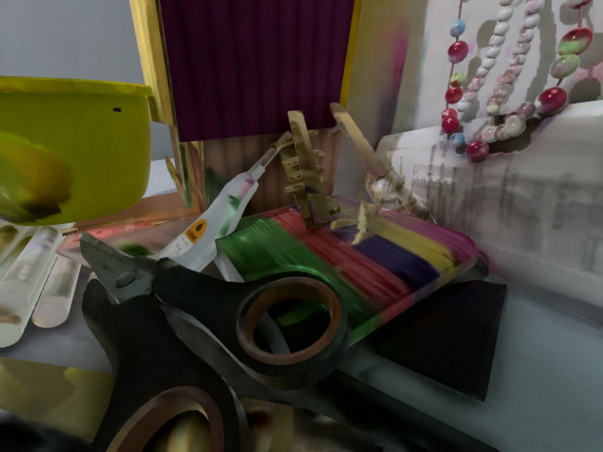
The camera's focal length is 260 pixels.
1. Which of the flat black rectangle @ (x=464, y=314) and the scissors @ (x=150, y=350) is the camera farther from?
flat black rectangle
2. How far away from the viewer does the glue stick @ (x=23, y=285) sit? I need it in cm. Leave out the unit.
10.4
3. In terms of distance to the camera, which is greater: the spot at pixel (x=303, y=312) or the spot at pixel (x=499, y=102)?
spot at pixel (x=499, y=102)
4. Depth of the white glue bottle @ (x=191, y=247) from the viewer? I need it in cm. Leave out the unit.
12.4
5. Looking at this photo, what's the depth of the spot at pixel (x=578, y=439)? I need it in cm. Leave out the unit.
6.5
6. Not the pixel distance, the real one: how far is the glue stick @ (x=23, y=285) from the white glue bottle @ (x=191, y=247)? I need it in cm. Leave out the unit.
6.4
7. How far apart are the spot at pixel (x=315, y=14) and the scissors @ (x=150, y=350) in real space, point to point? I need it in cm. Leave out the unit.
15.0
